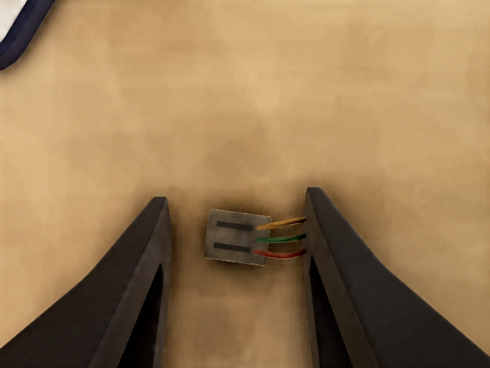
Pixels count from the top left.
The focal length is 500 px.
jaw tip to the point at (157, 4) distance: 0.056 meters
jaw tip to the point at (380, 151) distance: 0.038 meters
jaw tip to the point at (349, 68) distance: 0.045 meters
